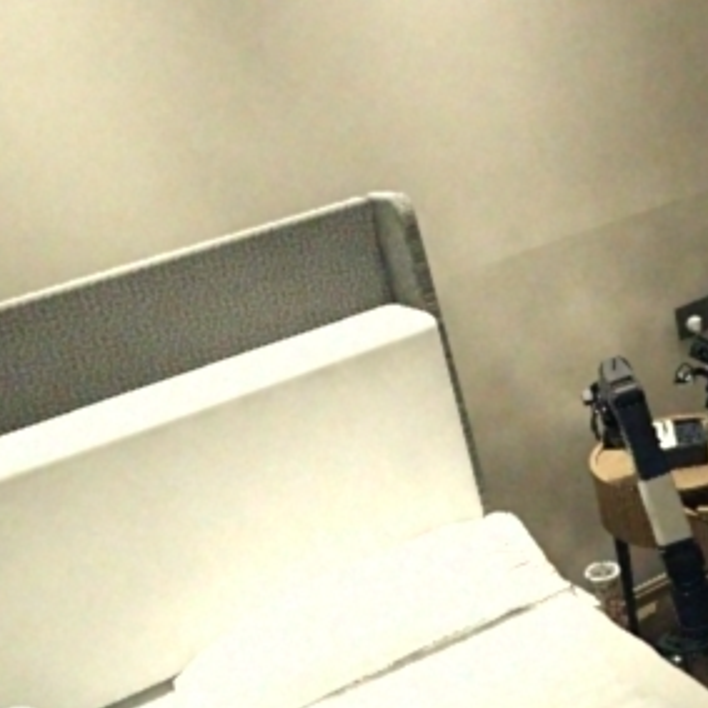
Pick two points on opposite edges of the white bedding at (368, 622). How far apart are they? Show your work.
Real size ≈ 73.9 cm
Edges: (177, 694), (544, 558)
Size in the image = √((544 − 177)² + (694 − 558)²) = 391 px
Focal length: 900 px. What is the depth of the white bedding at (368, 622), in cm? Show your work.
Depth = focal length × real size ÷ size in the image = 900 × 73.9 ÷ 391 = 170.1 cm
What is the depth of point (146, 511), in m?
1.605
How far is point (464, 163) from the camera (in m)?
1.956
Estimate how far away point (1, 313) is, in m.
1.597
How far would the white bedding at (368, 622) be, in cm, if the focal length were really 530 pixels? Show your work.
Depth = focal length × real size ÷ size in the image = 530 × 73.9 ÷ 391 = 100.2 cm
